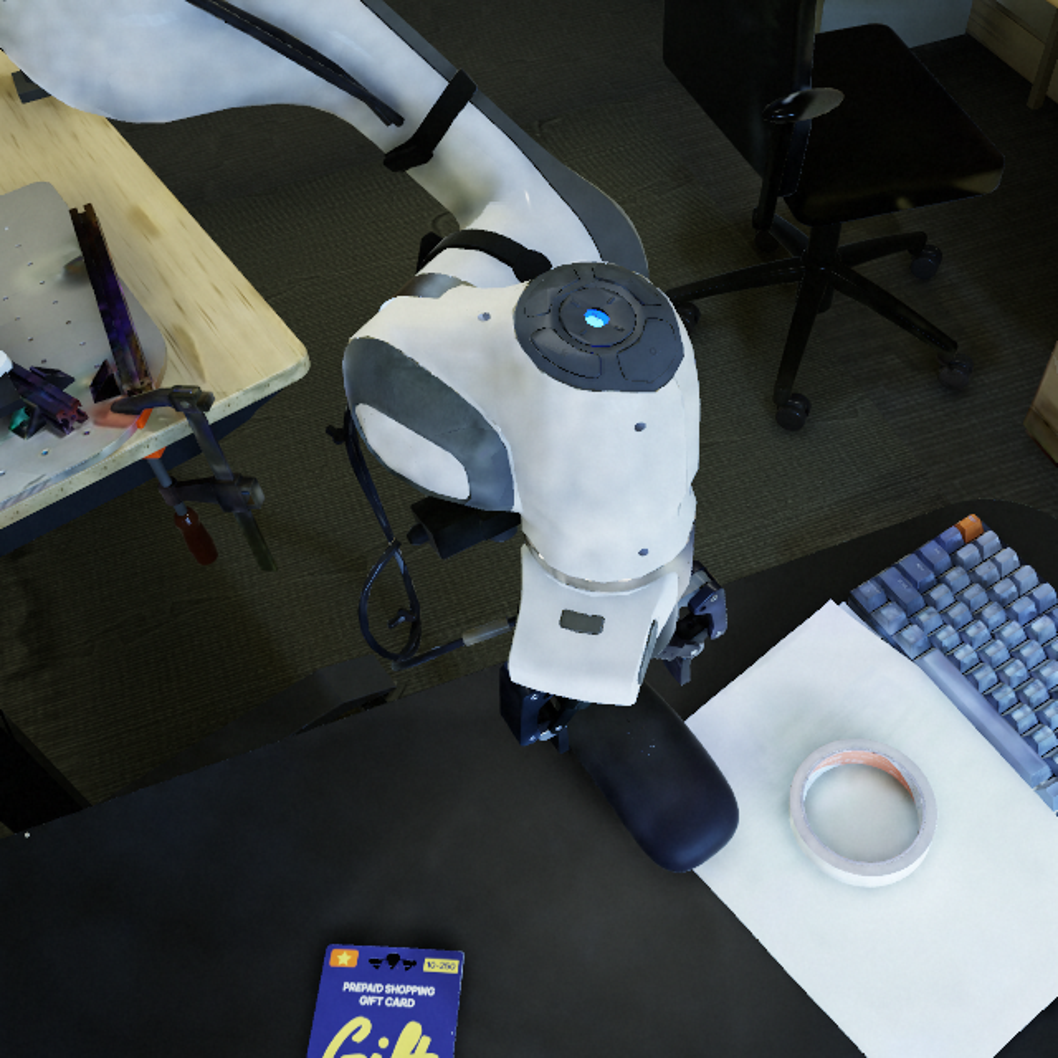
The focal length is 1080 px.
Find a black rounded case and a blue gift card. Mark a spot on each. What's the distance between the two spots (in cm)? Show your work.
Black rounded case: pixel (670, 797), depth ≈ 71.4 cm
Blue gift card: pixel (341, 1020), depth ≈ 68.4 cm
Difference across the image ≈ 25.1 cm
Depth difference = 71.4 − 68.4 = 3.0 cm
Distance = √(difference across the image² + depth difference²) = √(25.1² + 3.0²) = 25.3 cm
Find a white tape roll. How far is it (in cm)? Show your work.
Pixel: (876, 872)
Edge pixels: (788, 813), (937, 813)
Size in the image = 937 − 788 = 149 px
Physical size ≈ 9.4 cm
Distance from the camera = focal length × physical size / size in the image = 1080 × 9.4 / 149 = 68.1 cm
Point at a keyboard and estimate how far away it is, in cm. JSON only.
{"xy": [1009, 648], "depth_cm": 77.9}
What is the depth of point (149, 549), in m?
1.891
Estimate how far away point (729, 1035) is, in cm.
66.6
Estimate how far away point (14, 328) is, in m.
1.090
